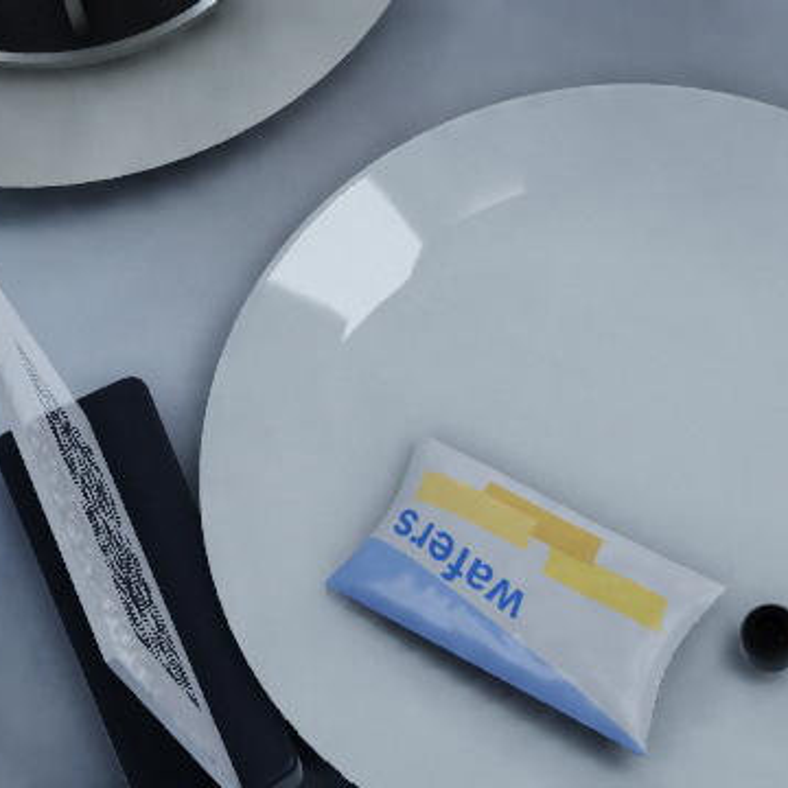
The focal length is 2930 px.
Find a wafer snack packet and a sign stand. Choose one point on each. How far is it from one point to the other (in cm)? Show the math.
Wafer snack packet: at (616, 607), depth ≈ 91.8 cm
Sign stand: at (103, 530), depth ≈ 84.1 cm
Offset across the image ≈ 15.0 cm
Depth offset = 91.8 - 84.1 = 7.7 cm
Straight-line distance = √(offset across the image² + depth offset²) = √(15.0² + 7.7²) = 16.9 cm
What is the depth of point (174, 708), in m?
0.809
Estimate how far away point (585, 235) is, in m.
0.997
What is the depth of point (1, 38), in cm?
101.3
